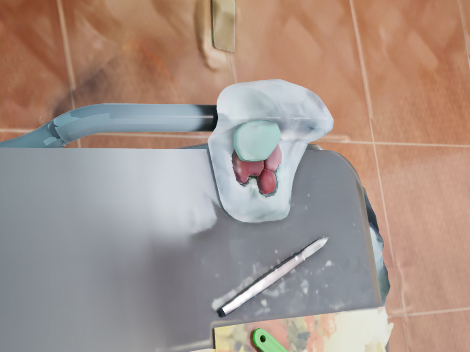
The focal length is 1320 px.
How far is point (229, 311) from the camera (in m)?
1.30
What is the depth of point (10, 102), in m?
2.24
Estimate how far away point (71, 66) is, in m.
2.34
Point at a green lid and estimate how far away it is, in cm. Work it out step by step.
Location: (258, 144)
Edge pixels: (257, 120), (257, 161)
Apparent size = 161 - 120 = 41 px
True size ≈ 4.1 cm
Depth = focal length · true size / apparent size = 1320 · 4.1 / 41 = 132.0 cm
